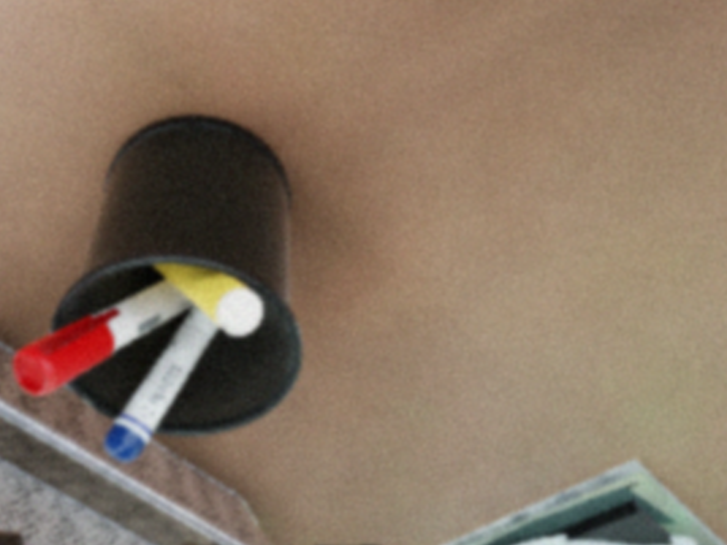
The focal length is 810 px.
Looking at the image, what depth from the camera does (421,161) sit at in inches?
14.11

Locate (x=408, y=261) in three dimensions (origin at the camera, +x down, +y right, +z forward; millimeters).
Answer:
(-5, 19, 393)

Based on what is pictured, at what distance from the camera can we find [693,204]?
0.385 meters

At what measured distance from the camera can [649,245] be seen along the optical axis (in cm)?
39.8

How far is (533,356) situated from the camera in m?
0.440

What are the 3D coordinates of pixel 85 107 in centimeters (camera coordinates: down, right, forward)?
(-6.9, -11.7, 32.7)

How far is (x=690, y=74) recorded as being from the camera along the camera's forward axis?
34.4 cm

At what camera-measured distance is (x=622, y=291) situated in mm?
415

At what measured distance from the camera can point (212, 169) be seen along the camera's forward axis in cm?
30.5

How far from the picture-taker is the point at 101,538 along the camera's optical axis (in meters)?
0.382
